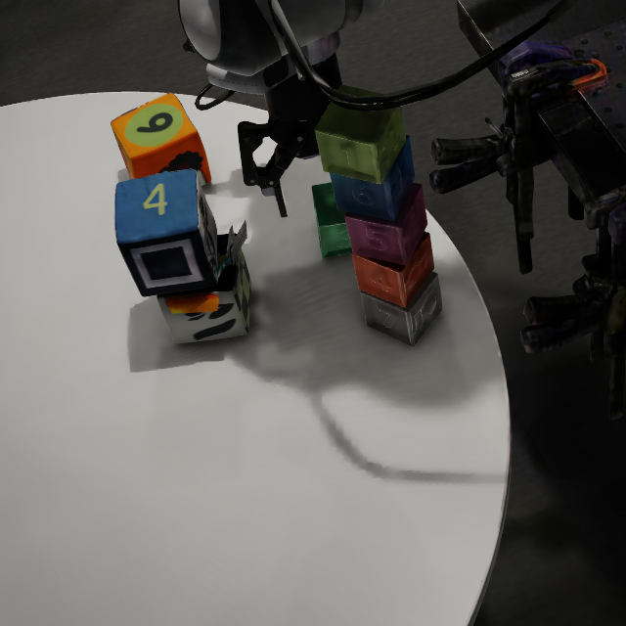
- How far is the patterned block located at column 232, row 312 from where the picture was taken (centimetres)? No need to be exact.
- 116 cm from the camera.
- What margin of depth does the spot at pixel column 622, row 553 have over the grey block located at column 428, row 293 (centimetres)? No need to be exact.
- Just about 62 cm.
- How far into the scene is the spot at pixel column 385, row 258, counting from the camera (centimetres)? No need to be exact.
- 108 cm or so.
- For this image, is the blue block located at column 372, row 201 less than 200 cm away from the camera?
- yes
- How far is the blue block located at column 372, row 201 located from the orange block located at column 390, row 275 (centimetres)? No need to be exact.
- I'd say 9 cm.
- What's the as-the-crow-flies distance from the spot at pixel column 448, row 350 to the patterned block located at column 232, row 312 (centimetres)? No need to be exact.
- I get 21 cm.
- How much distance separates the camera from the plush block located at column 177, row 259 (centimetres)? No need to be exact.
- Roughly 110 cm from the viewpoint.
